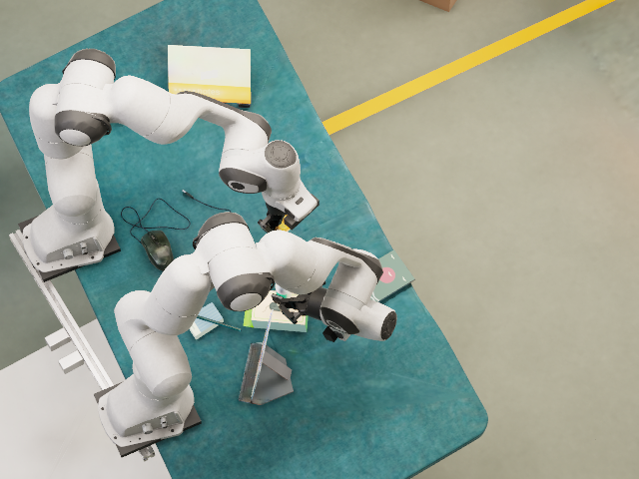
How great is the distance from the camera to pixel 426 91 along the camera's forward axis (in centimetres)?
556.3

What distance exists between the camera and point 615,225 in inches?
210.77

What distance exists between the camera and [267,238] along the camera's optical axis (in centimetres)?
379.8

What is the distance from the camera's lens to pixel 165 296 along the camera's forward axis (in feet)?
12.425

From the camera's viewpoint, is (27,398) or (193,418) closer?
(193,418)

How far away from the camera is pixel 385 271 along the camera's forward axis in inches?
174.55

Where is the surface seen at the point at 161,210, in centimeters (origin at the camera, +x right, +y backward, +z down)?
(-39.4, -453.1, -7.3)

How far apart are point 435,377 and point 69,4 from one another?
6.691 feet

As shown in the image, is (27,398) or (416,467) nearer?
(416,467)

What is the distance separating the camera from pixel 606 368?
514.4 cm

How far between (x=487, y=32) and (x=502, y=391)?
120.5 centimetres

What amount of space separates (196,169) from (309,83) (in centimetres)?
107.2

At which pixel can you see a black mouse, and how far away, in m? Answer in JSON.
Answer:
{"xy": [159, 239], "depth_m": 4.455}

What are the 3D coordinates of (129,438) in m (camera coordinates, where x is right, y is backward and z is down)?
(-0.442, -4.232, 0.463)

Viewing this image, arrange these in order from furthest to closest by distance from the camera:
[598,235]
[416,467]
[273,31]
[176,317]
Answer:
[598,235] → [273,31] → [416,467] → [176,317]

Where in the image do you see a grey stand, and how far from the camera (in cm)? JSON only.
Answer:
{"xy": [261, 379], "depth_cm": 431.6}

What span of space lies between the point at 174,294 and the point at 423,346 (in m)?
0.822

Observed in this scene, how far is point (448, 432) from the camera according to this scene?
13.986ft

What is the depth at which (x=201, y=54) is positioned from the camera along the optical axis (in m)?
4.600
